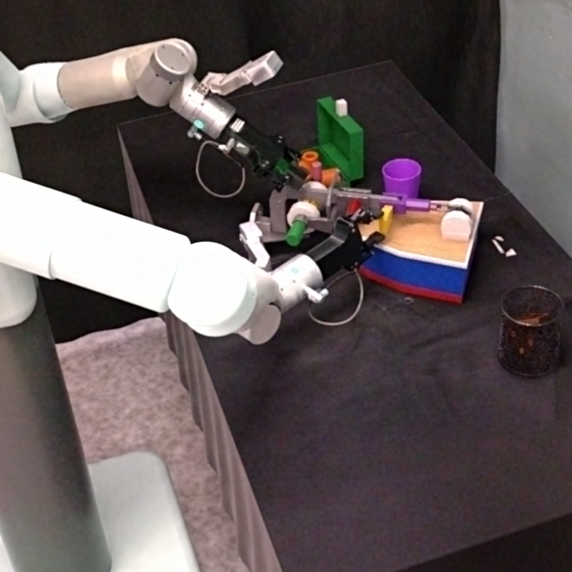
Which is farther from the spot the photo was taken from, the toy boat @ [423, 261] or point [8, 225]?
toy boat @ [423, 261]
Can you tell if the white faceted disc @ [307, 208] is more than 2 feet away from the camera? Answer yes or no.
Yes
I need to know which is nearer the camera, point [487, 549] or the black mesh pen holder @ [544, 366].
point [487, 549]
